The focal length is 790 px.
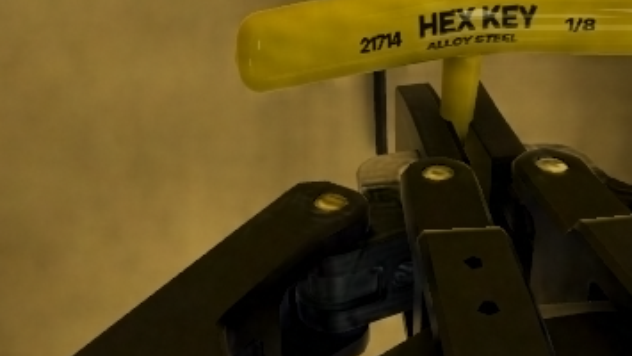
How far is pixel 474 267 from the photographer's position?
0.100m

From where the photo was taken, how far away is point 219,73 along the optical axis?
0.703 feet

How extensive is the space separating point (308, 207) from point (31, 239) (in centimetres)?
16.6

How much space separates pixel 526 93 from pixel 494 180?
88 millimetres

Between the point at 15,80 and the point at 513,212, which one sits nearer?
the point at 513,212

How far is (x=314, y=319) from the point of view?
0.415ft

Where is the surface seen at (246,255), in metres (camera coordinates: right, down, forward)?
(-0.010, 0.011, 0.110)

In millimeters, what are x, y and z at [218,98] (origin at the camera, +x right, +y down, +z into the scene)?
(-27, -22, 220)

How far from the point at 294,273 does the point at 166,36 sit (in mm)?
114

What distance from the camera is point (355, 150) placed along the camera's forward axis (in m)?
0.232

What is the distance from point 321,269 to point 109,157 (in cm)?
13.1

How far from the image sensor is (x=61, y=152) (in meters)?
0.233

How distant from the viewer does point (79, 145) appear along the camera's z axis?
9.09 inches

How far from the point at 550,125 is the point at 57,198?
150mm

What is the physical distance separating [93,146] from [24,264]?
0.061 meters

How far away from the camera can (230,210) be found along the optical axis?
249 mm

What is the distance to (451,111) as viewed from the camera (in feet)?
0.480

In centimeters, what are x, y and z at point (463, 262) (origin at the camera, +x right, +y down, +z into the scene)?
(1.8, 1.0, 9.9)

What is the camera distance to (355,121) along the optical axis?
0.225 metres

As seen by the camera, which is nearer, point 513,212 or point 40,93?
point 513,212
